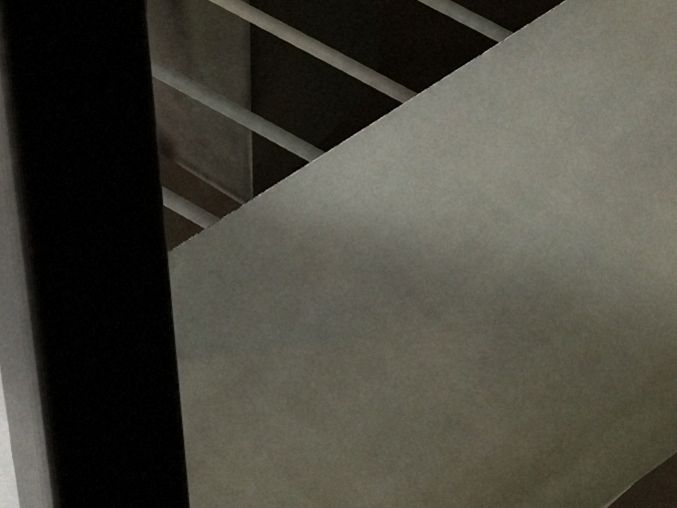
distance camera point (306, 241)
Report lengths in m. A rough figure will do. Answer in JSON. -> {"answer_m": 0.70}
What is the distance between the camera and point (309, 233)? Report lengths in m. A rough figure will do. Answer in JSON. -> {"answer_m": 0.70}
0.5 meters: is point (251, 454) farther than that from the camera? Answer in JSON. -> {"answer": true}
